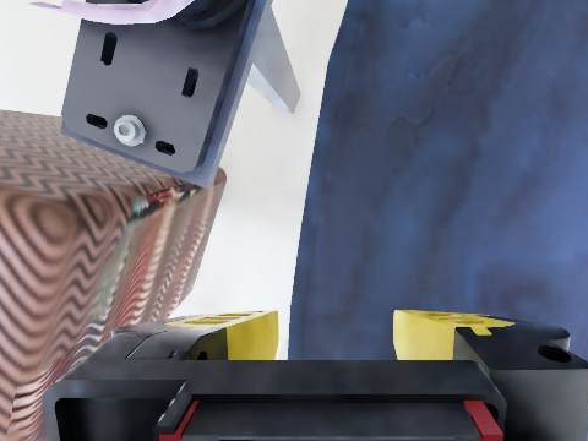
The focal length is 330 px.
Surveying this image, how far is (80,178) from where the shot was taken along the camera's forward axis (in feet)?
1.038

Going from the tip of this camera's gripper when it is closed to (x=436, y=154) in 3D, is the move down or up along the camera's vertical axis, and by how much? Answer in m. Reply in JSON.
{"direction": "up", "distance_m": 0.085}

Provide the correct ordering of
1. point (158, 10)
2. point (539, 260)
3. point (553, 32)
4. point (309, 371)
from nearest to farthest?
point (309, 371)
point (158, 10)
point (553, 32)
point (539, 260)

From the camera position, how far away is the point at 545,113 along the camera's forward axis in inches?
6.55

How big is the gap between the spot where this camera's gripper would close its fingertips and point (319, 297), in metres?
0.106

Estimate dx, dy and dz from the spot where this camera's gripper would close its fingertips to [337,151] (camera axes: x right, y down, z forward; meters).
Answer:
(0.012, -0.091, 0.083)

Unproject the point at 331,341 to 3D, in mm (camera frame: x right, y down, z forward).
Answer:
(29, 91, 243)

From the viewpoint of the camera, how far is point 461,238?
0.192 meters

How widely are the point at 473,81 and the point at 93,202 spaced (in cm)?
29.3

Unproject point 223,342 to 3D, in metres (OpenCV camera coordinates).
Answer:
(-0.016, 0.028, 0.077)

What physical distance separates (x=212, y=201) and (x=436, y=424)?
0.588 metres

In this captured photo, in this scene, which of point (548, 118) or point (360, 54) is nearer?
point (548, 118)

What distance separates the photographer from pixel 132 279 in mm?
388

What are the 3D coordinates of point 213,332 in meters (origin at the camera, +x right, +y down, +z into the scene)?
(-0.017, 0.024, 0.072)

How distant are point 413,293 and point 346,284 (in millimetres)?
48

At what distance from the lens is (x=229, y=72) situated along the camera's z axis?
0.562ft

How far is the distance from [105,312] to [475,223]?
0.353m

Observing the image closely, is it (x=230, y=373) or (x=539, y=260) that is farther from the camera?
(x=539, y=260)

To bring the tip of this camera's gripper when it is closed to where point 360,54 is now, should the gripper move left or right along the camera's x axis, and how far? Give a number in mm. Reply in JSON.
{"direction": "right", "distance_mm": 24}

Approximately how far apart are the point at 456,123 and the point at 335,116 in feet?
0.250

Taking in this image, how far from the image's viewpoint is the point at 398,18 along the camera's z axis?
0.187 metres

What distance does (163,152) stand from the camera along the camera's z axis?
0.179 meters

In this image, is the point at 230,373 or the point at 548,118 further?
the point at 548,118

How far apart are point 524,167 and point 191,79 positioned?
0.189 meters

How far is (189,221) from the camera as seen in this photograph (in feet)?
1.680

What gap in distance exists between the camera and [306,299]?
0.806 ft

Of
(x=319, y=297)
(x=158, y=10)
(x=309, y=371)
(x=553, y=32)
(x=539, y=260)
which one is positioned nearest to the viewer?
(x=309, y=371)
